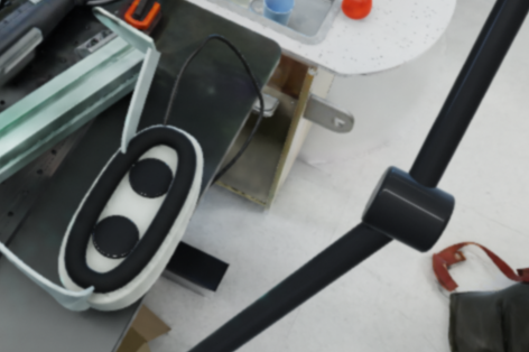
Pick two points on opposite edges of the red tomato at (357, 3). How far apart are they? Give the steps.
True size ≈ 4.5 cm
Edge pixels: (341, 3), (372, 3)
Apparent size = 372 − 341 = 31 px
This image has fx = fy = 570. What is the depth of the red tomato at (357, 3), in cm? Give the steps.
Depth = focal length × true size / apparent size = 570 × 4.5 / 31 = 82.7 cm
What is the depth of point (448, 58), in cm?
161.5
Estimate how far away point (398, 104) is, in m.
1.533
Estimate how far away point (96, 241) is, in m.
0.487
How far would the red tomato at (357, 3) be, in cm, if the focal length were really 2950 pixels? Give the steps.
Depth = focal length × true size / apparent size = 2950 × 4.5 / 31 = 428.2 cm
